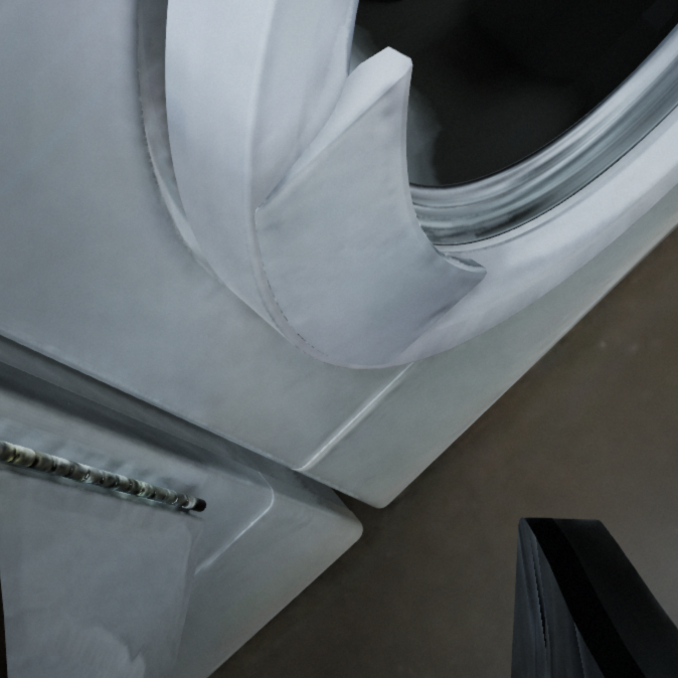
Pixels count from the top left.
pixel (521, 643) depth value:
0.080 meters
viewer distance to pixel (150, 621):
0.443 meters
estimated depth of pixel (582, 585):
0.066 meters
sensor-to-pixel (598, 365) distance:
0.889 meters
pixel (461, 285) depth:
0.417 meters
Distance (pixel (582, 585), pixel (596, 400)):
0.848 meters
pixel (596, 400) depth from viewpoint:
0.879 meters
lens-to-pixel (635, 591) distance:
0.065 meters
